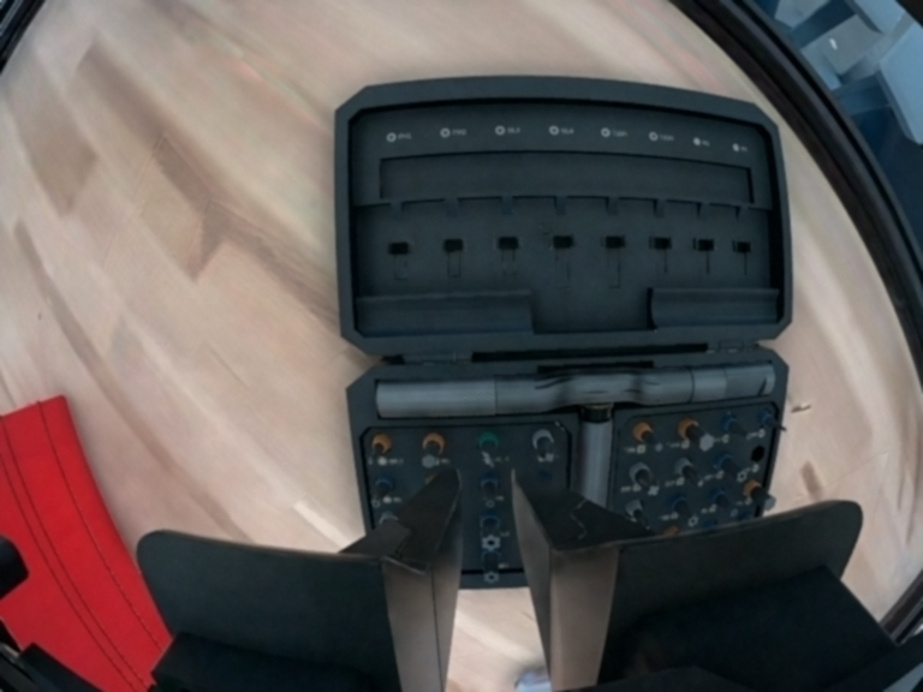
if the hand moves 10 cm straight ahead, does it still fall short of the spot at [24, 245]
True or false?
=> false
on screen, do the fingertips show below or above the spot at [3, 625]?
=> The fingertips appear above the spot at [3, 625] in the picture.
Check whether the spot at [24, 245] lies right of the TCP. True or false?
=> false
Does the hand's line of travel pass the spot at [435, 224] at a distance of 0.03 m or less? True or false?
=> false
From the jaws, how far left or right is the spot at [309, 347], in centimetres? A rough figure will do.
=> Roughly 6 cm to the left for the spot at [309, 347].
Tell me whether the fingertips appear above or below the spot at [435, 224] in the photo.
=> In the photo, the fingertips are below the spot at [435, 224].
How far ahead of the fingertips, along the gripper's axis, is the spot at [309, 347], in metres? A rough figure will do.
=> 0.05 m ahead.
